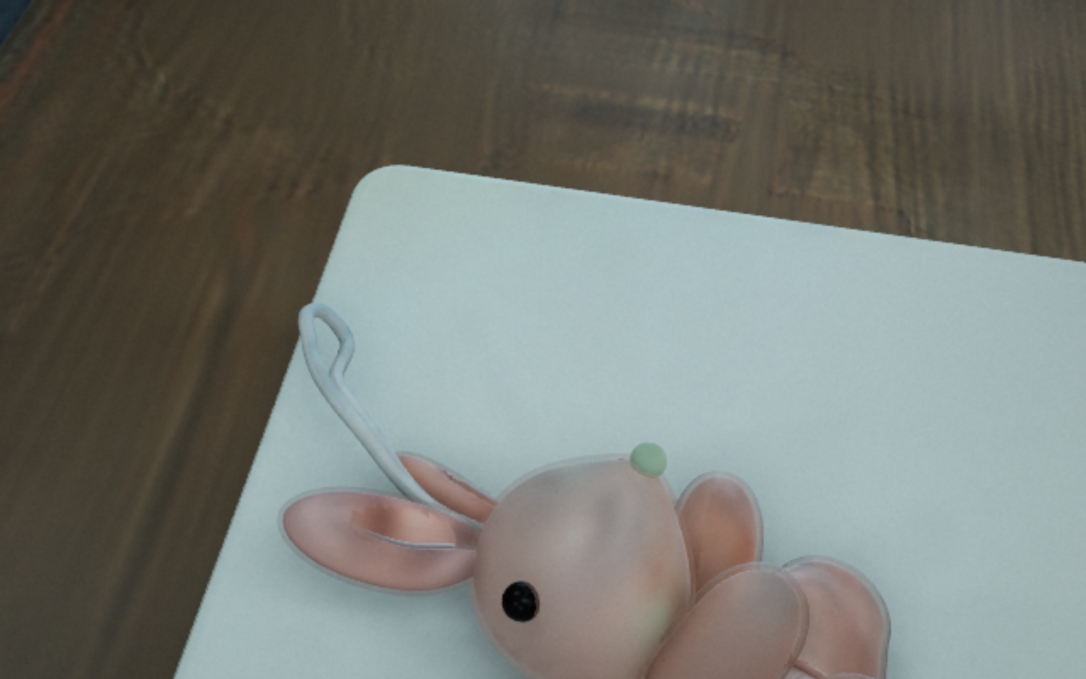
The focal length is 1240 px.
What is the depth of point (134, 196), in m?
0.375
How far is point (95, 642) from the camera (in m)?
0.286
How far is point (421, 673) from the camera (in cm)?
17.7
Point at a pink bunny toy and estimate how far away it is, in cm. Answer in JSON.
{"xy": [572, 537], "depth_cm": 14.9}
